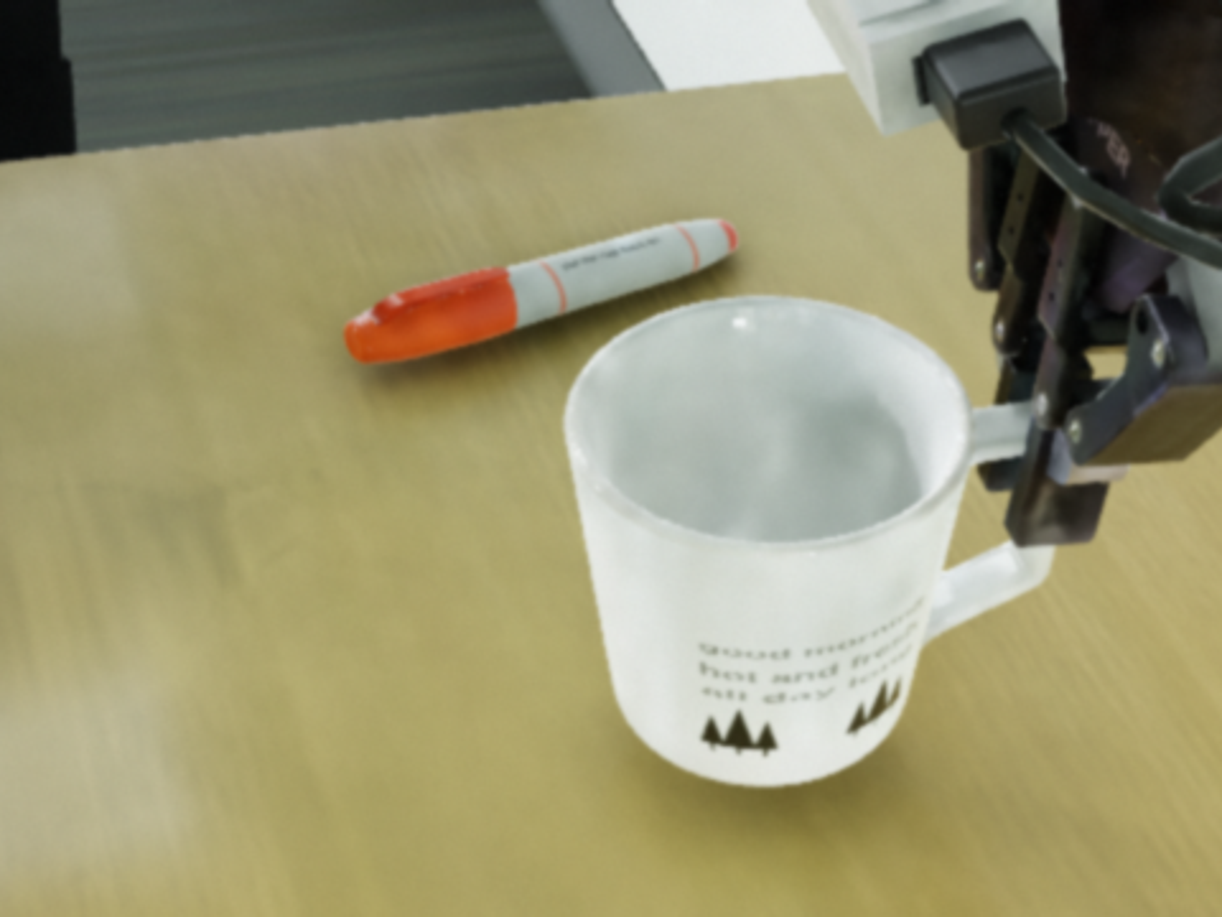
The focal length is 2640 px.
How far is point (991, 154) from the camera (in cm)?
64.1
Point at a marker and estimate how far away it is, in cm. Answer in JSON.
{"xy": [645, 255], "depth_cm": 82.8}
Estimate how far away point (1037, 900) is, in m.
0.647
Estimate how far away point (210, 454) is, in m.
0.752
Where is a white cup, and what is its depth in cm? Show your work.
Position in the image: (726, 482)
Opposite edges: (774, 295), (863, 756)
Apparent span = sqrt((863 - 774)^2 + (756 - 295)^2) = 470 px
True span ≈ 11.4 cm
Distance from the camera = focal length * true span / apparent span = 2640 * 11.4 / 470 = 64.0 cm
